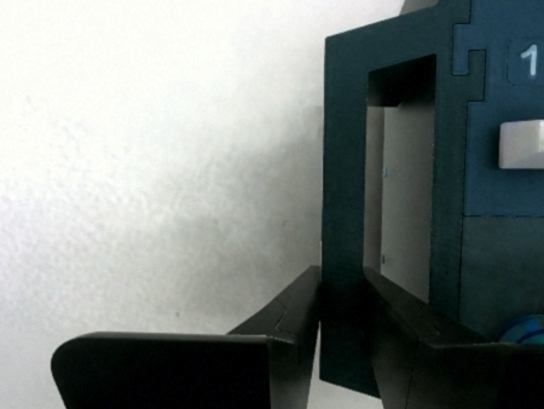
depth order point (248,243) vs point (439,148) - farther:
Point (248,243)
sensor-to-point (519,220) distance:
8.0 centimetres
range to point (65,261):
20.8 centimetres
